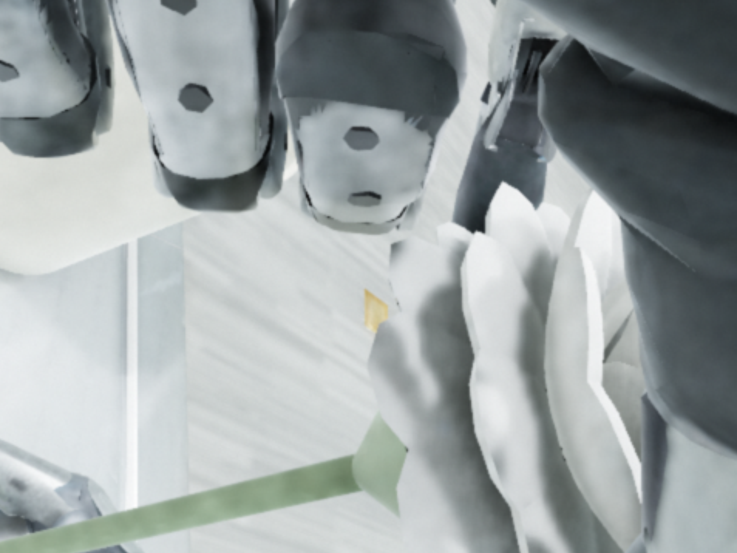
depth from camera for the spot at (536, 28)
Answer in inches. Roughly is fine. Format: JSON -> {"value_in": 4}
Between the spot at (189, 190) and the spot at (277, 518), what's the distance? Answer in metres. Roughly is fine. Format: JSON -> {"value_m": 1.77}
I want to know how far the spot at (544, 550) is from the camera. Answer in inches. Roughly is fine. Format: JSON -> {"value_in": 3}
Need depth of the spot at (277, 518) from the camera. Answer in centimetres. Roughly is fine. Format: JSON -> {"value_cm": 177}
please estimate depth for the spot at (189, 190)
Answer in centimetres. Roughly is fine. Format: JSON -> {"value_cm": 8}
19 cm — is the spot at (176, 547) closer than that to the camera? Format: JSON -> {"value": false}
